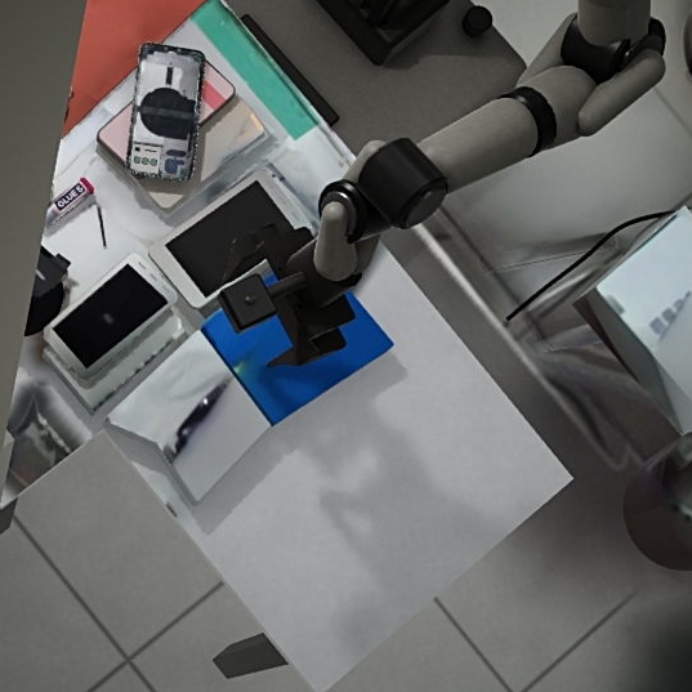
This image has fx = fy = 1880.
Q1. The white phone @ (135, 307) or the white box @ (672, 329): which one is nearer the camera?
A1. the white phone

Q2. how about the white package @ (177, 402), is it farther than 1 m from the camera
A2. yes

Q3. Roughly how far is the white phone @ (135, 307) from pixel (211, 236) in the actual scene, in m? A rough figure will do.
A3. 0.1 m

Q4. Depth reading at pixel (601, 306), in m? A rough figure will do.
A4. 2.4 m

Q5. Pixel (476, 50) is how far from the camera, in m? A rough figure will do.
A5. 2.7 m

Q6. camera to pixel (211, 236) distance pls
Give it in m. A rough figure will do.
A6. 1.9 m

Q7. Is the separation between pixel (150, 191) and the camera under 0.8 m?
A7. no

